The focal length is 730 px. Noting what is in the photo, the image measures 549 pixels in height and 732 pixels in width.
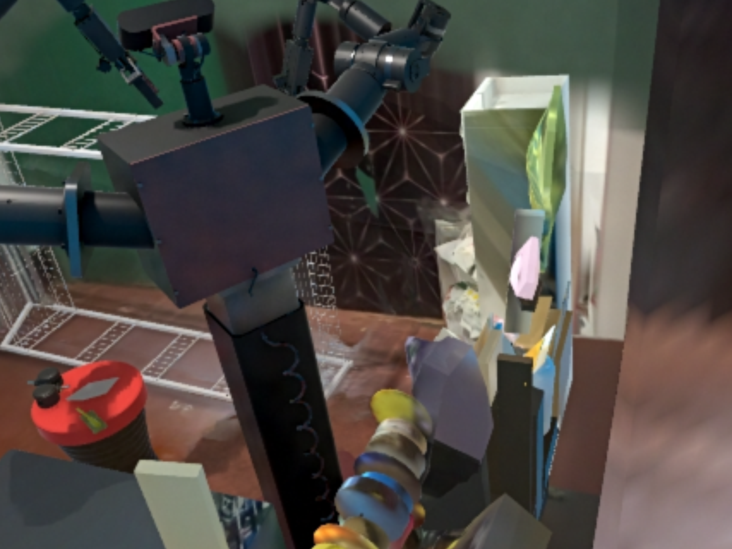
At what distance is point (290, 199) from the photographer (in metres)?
1.307

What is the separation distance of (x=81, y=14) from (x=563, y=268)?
1268 millimetres

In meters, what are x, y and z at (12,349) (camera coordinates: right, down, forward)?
(-1.304, 0.280, 2.791)

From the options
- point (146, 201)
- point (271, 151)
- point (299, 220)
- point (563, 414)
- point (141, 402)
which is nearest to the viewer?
point (146, 201)

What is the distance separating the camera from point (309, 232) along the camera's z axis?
135.6 cm

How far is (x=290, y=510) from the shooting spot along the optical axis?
1.625 m

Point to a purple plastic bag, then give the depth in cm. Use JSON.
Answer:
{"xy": [453, 397], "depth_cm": 121.9}

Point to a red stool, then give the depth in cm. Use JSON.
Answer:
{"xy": [105, 450], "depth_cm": 176.9}

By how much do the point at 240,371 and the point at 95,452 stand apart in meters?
0.581

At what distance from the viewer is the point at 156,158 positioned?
45.14 inches

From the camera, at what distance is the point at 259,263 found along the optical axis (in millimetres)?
1321

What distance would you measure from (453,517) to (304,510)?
1.338 feet

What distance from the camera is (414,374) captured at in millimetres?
1257

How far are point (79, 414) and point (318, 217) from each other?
0.822 m

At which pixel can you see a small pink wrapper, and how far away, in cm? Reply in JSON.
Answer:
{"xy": [525, 277], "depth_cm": 109.0}

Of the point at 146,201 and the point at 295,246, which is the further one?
the point at 295,246

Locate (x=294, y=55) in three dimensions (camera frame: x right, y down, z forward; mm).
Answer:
(-179, -550, 1913)

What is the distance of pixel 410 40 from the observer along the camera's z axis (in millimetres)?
1683

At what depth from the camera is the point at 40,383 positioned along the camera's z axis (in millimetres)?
1815

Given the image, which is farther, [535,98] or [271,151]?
[535,98]
